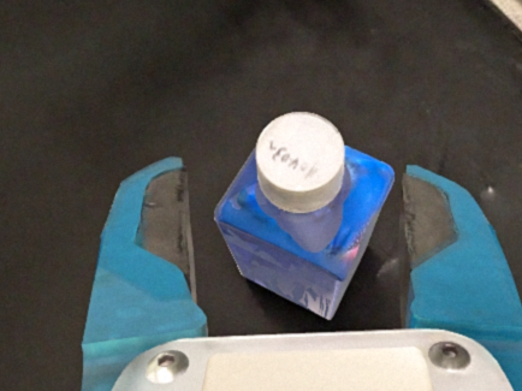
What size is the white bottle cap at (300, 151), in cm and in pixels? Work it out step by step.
True span ≈ 4.5 cm
Edge pixels: (300, 112), (300, 212)
Span in pixels = 212 - 112 = 100 px
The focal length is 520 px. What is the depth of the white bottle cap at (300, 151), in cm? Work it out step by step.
Depth = focal length × true span / span in pixels = 520 × 4.5 / 100 = 23.4 cm
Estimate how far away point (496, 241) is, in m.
0.14
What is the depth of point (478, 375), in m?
0.09
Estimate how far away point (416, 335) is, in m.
0.10
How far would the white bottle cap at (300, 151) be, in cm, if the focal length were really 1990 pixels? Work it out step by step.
Depth = focal length × true span / span in pixels = 1990 × 4.5 / 100 = 89.5 cm
